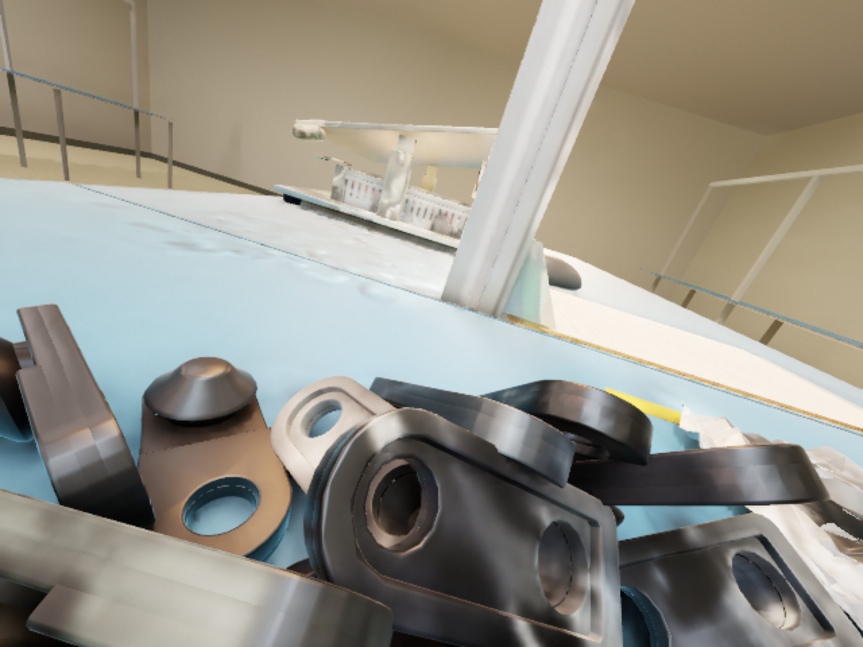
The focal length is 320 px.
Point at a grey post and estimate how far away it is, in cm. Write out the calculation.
Location: (527, 119)
Edge pixels: (497, 132), (566, 161)
Span in the image = sqrt((566 - 497)^2 + (161 - 132)^2) = 75 px
Physical span ≈ 4.0 cm
Distance = focal length * physical span / span in the image = 320 * 4.0 / 75 = 17.1 cm
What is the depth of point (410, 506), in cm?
5.8
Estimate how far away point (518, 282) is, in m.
0.200
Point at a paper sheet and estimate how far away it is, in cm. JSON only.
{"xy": [630, 333], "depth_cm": 26.4}
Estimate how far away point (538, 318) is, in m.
0.207
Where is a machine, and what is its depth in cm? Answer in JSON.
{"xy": [393, 140], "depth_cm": 42.5}
